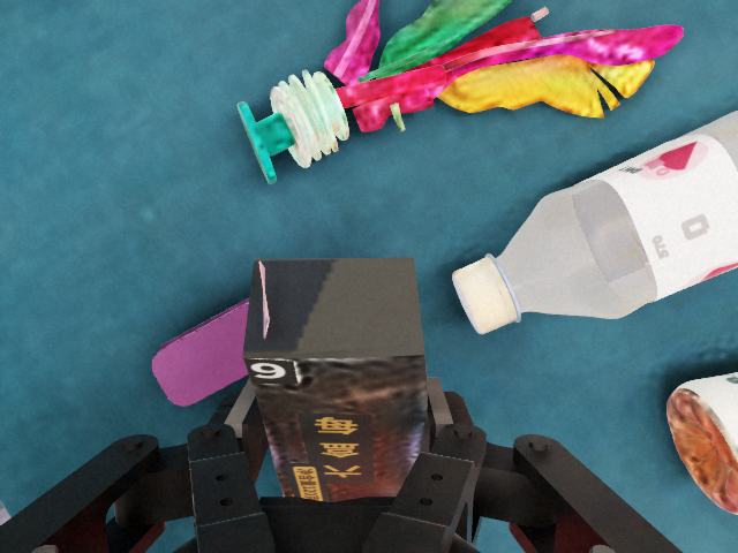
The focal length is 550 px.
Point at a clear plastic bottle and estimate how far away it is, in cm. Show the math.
Position in the image: (662, 229)
Opposite edges: (605, 170), (663, 298)
Span in pixels = √((663 - 605)² + (298 - 170)²) = 141 px
Real span ≈ 6.0 cm
Depth = focal length × real span / span in pixels = 550 × 6.0 / 141 = 23.4 cm
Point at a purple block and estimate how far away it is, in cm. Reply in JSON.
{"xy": [189, 366], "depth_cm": 25.5}
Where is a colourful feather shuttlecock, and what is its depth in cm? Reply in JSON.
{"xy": [483, 88], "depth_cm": 26.9}
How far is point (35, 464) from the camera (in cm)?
29.9
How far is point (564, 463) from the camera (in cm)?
13.1
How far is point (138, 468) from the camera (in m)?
0.13
